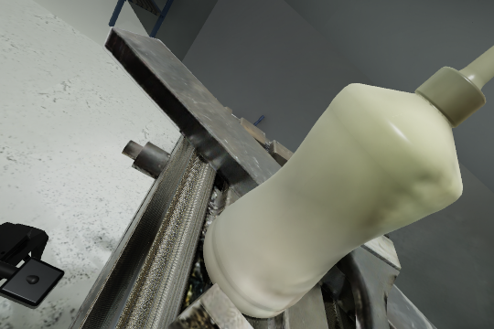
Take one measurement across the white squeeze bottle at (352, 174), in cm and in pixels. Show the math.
Physical size ≈ 15.5 cm
Edges: (205, 268), (444, 116)
Size in the image = √((444 − 205)² + (268 − 116)²) = 283 px
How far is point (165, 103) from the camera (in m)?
0.258
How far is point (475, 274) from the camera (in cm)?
133.5
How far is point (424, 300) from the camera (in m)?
1.457
